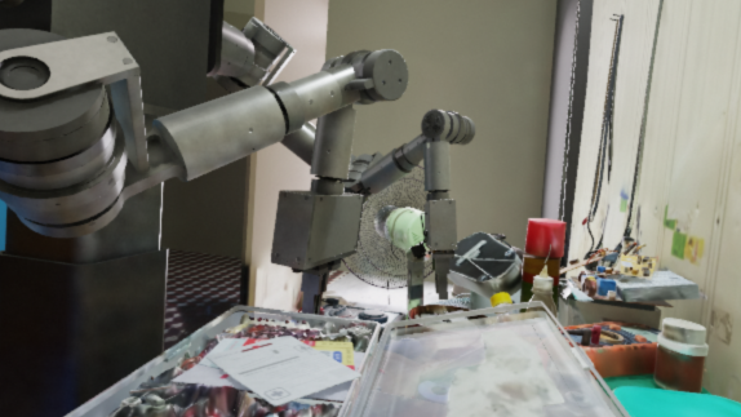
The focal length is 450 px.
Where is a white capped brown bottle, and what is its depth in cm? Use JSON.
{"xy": [675, 366], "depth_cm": 51.6}
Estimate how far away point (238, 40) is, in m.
0.895
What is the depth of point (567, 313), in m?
0.691
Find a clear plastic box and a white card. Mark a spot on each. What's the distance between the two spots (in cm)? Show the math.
Clear plastic box: at (510, 408), depth: about 29.6 cm
White card: at (269, 378), depth: about 35.0 cm
Gap in the image plane: about 17.3 cm
Depth gap = 35.0 - 29.6 = 5.4 cm
Distance = sqrt(gap in the image plane^2 + depth gap^2) = sqrt(17.3^2 + 5.4^2) = 18.1 cm
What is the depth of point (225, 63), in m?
0.888
